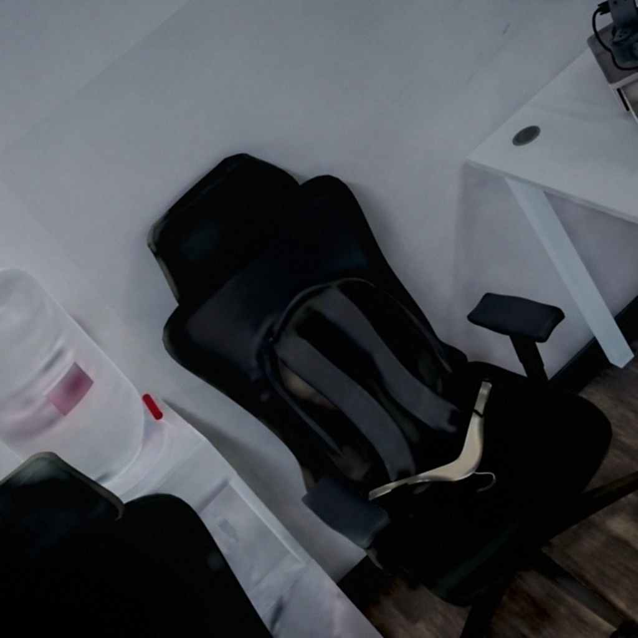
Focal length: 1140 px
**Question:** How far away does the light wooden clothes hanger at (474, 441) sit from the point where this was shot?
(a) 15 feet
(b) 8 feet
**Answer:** b

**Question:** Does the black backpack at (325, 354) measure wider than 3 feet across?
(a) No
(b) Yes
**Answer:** a

